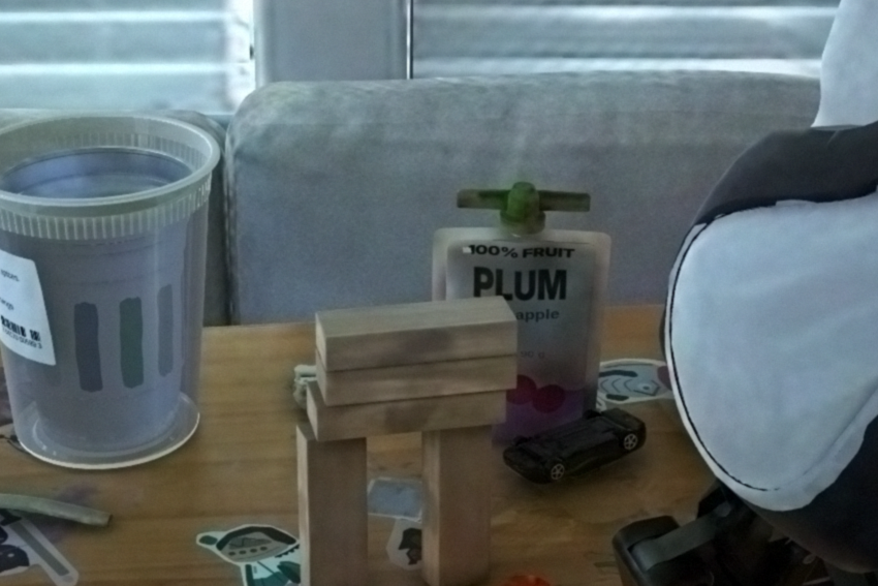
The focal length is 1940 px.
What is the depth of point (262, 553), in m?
0.817
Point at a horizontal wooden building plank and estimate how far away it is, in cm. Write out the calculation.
Location: (481, 407)
Edges: (306, 411), (506, 411)
Size in pixels = 506 - 306 = 200 px
Real size: about 7.8 cm
Depth = focal length * real size / size in pixels = 1940 * 7.8 / 200 = 75.7 cm
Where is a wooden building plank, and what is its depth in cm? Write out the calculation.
Location: (478, 335)
Edges: (316, 341), (517, 323)
Size in pixels = sqrt((517 - 316)^2 + (341 - 323)^2) = 202 px
Real size: about 7.8 cm
Depth = focal length * real size / size in pixels = 1940 * 7.8 / 202 = 74.9 cm
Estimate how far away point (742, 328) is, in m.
0.416
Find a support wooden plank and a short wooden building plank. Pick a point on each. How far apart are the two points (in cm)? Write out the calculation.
Support wooden plank: pixel (335, 552), depth: about 77.2 cm
Short wooden building plank: pixel (351, 390), depth: about 74.4 cm
Offset across the image: about 6.8 cm
Depth offset = 77.2 - 74.4 = 2.8 cm
Distance = sqrt(offset across the image^2 + depth offset^2) = sqrt(6.8^2 + 2.8^2) = 7.4 cm
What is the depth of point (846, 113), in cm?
51.9
